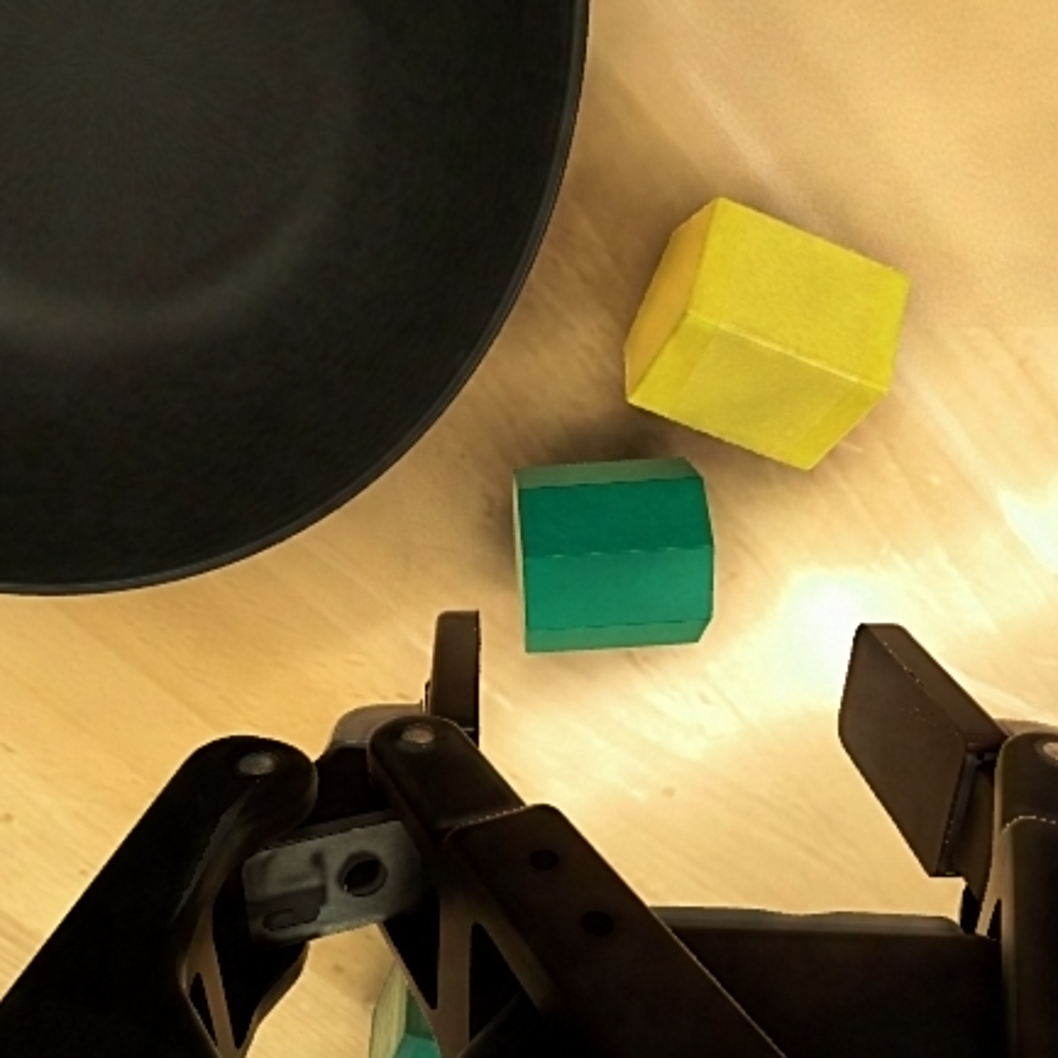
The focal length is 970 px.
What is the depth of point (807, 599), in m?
0.231
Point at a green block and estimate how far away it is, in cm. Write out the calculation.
Location: (619, 577)
Edges: (515, 560), (713, 548)
Size in the image = √((713 − 515)² + (560 − 548)²) = 198 px
Real size ≈ 3.8 cm
Distance from the camera = focal length × real size ÷ size in the image = 970 × 3.8 ÷ 198 = 18.6 cm
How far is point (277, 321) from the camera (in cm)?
19.8
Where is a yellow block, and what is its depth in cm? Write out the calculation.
Location: (707, 350)
Edges: (649, 288), (889, 388)
Size in the image = √((889 − 649)² + (388 − 288)²) = 260 px
Real size ≈ 5.0 cm
Distance from the camera = focal length × real size ÷ size in the image = 970 × 5.0 ÷ 260 = 18.7 cm
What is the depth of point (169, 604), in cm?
23.2
